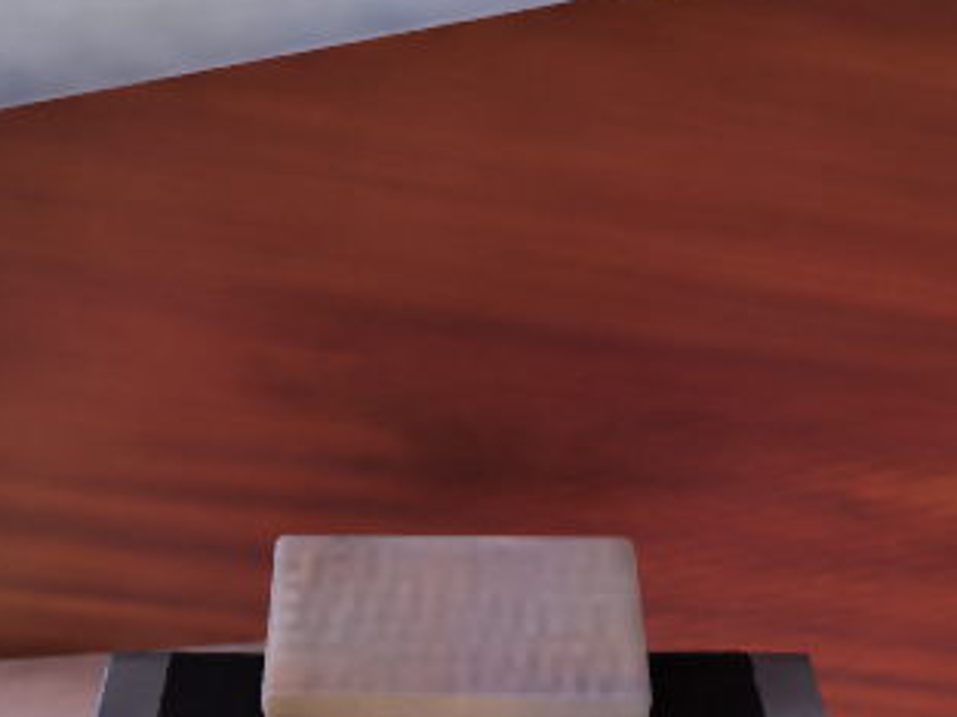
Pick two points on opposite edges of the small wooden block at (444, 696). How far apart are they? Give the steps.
Actual size: about 2.9 cm
Edges: (261, 696), (652, 696)
Apparent size = 652 - 261 = 391 px
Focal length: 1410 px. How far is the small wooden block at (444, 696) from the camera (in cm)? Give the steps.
Depth = focal length * actual size / apparent size = 1410 * 2.9 / 391 = 10.5 cm
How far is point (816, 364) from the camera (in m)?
0.126
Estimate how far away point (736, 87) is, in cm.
10.4
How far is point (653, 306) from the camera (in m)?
0.120
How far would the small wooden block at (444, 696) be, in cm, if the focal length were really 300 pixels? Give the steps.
Depth = focal length * actual size / apparent size = 300 * 2.9 / 391 = 2.2 cm
